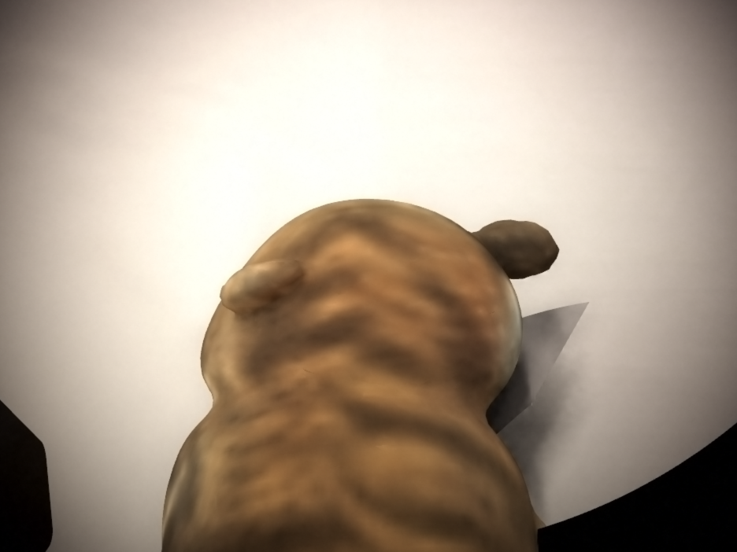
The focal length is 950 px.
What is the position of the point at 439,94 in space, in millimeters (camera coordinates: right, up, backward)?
(20, 50, -260)

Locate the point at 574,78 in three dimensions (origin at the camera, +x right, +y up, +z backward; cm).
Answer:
(5.7, 5.5, -26.3)

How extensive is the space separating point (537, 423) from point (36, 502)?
12.9cm

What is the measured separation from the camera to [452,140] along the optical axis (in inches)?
9.90

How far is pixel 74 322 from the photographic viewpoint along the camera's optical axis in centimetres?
22.2

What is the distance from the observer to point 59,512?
197mm

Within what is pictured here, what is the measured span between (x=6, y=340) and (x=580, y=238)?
13.8 cm

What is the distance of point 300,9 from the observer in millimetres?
279

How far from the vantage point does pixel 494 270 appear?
0.161 metres

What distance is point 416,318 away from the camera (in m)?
0.145

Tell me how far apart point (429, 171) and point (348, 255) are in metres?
0.097

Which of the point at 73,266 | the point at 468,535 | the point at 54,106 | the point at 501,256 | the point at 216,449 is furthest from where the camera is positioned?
the point at 54,106

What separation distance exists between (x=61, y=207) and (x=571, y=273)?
0.128 metres

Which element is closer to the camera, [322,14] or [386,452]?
[386,452]

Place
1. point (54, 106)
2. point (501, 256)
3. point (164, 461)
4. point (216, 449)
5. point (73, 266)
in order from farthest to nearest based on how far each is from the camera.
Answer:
point (54, 106)
point (73, 266)
point (164, 461)
point (501, 256)
point (216, 449)

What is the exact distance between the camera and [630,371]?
0.701ft

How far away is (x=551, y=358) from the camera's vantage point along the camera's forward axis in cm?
18.6

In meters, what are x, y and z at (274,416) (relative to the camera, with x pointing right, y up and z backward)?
(-0.014, -0.020, -0.138)

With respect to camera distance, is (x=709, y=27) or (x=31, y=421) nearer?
(x=31, y=421)

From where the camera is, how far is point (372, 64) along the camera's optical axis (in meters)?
0.267

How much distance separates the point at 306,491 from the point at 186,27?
189 mm

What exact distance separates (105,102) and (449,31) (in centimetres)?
9.9

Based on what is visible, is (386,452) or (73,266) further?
(73,266)
